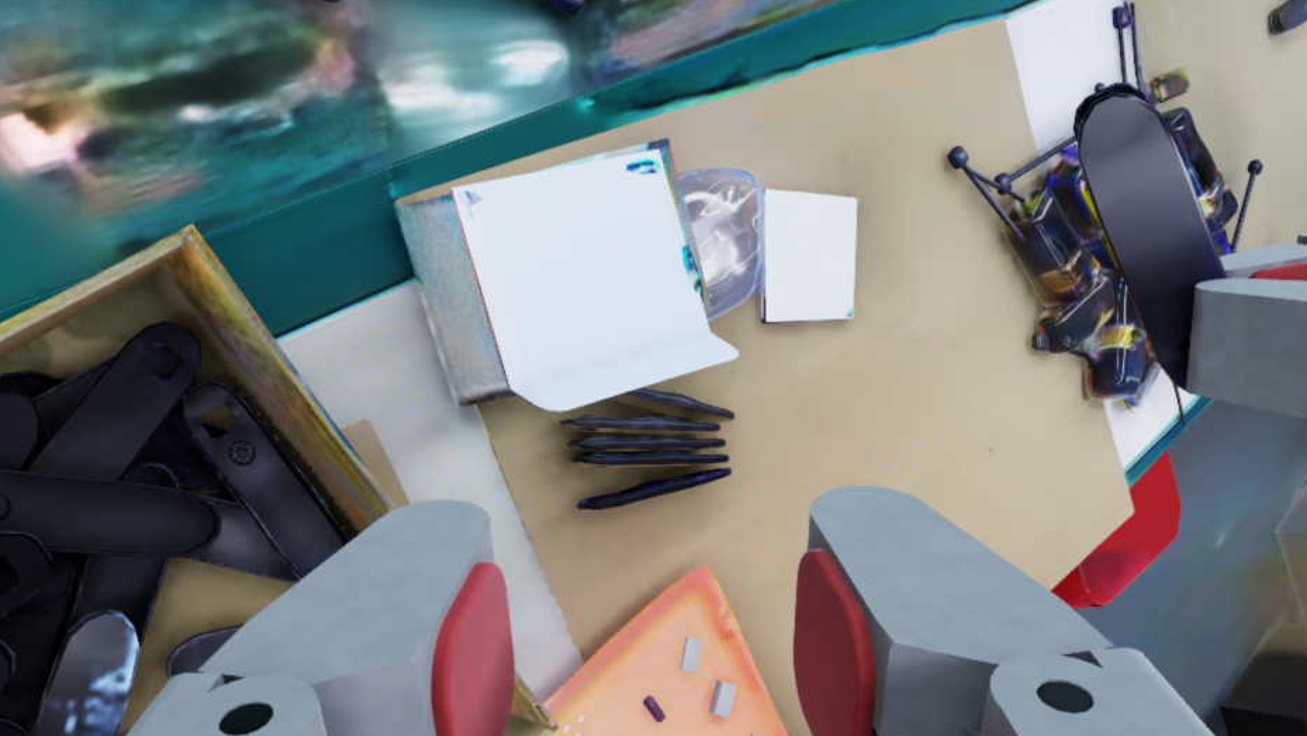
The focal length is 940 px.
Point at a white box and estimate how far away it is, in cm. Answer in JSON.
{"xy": [514, 301], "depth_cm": 41.5}
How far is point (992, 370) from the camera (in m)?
0.71
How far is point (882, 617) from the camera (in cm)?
12.4
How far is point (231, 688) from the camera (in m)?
0.11
